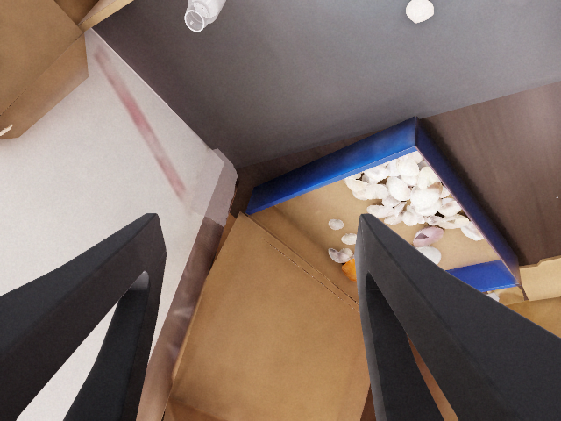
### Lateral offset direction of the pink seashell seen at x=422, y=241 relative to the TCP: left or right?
Right

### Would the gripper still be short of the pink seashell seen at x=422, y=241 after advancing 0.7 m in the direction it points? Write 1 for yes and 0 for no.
0

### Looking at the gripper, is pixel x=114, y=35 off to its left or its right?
Left

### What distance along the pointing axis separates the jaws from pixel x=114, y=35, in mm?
Approximately 312 mm

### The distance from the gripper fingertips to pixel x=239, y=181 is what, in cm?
Approximately 40.4 cm

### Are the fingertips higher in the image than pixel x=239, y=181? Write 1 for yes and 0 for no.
0

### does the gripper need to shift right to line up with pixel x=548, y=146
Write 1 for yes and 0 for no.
1

